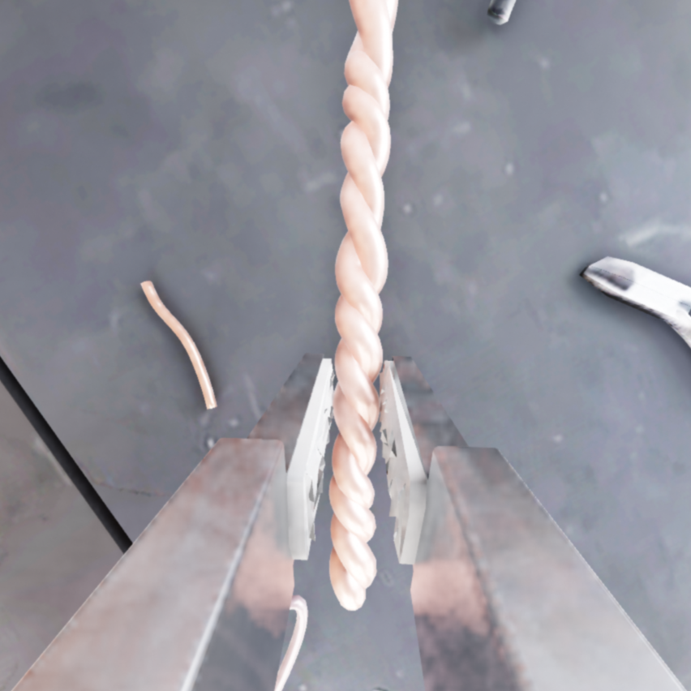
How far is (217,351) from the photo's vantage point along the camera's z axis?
0.382ft

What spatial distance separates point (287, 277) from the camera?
4.56 inches

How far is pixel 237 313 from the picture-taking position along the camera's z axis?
116mm

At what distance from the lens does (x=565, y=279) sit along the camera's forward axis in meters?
0.112

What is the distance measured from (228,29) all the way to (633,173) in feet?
0.522

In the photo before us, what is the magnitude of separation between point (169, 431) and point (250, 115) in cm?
12.4

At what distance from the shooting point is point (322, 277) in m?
0.115

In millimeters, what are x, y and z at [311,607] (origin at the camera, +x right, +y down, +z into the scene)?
(-13, 106, 114)

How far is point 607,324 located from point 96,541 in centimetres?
21.8

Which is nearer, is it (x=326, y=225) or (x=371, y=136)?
(x=371, y=136)

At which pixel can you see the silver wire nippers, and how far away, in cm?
[607,276], 10.6 cm

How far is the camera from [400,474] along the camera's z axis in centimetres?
3.9

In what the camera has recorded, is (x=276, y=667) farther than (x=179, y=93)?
No

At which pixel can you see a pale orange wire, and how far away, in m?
[193,354], 0.113 m

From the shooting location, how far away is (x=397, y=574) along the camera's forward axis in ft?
0.369

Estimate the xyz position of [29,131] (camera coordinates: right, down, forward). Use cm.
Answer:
(-11.9, -8.0, 12.0)

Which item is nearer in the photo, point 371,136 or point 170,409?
point 371,136

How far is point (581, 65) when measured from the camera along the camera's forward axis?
0.371 feet

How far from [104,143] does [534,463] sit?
0.671 feet
